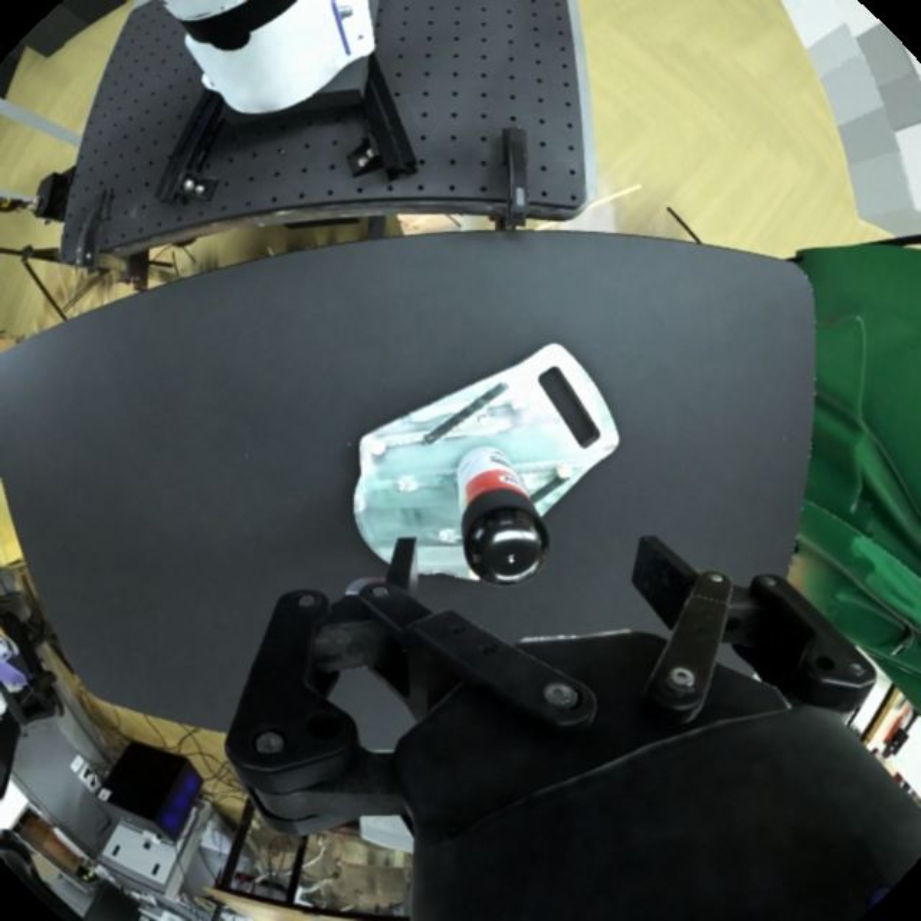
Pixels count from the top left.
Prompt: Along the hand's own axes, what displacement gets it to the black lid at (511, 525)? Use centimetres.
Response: You'd move 0.4 cm right, 1.5 cm down and 5.9 cm forward.

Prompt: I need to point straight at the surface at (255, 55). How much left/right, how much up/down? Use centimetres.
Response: Translate 18.8 cm left and 34.5 cm up.

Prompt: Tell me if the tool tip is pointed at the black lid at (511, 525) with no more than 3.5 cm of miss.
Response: Yes.

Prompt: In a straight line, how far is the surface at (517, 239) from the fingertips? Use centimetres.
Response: 33.1 cm away.

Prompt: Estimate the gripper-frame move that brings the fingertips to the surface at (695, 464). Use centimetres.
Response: The TCP reaches the surface at (695, 464) after a tool-frame translation of 25.7 cm right, 3.2 cm down and 26.1 cm forward.

